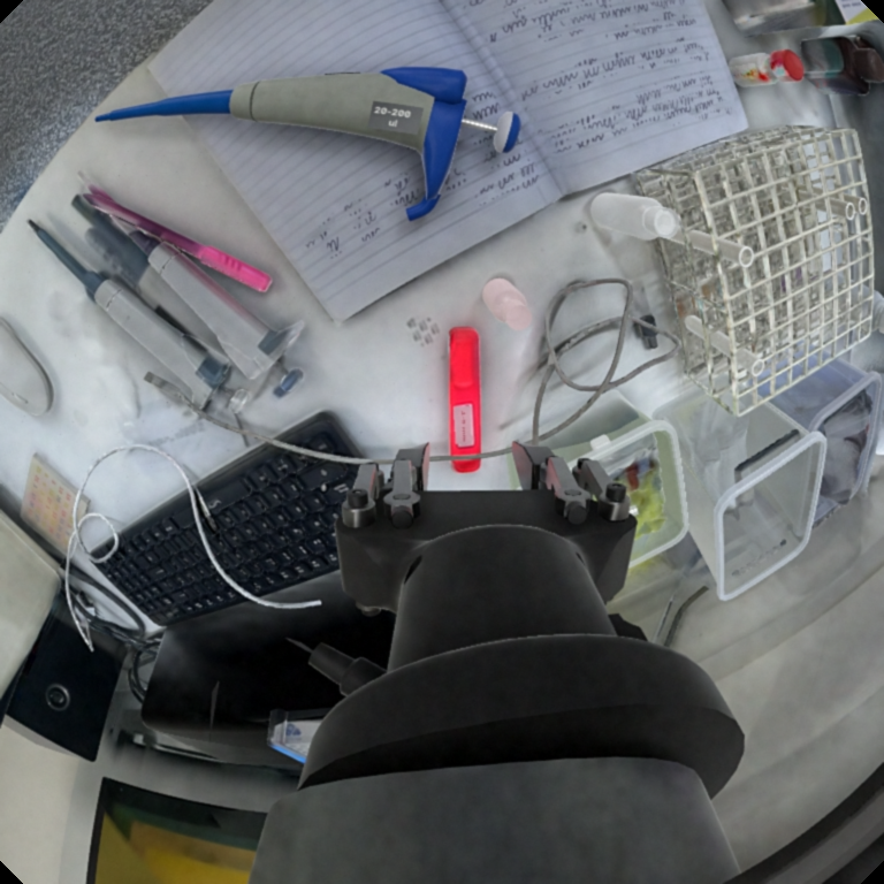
For the TCP to aim directly at the red rectangular case located at (460,368), the required in-plane correction is 0.5 cm left and 3.9 cm up.
The gap between the jaw tips and the cream test tube rack located at (756,298) is about 27.1 cm.
To face the grey cable located at (551,358) head-on, the arm should shift in its camera frame up.
The along-axis distance from the fingertips to the grey cable located at (551,358) works out to 4.2 cm.
In the gripper's frame, the grey pipette located at (207,378) sits relative to its pointing line, up or down, at 4.0 cm up.
The arm's lateral step to align the jaws with the grey pipette located at (207,378) is 17.3 cm left.
Counting only the direction the gripper points, the grey pipette located at (207,378) is ahead of the jaw tips by 2.2 cm.
Distance from the fingertips to point (597,426): 10.3 cm.
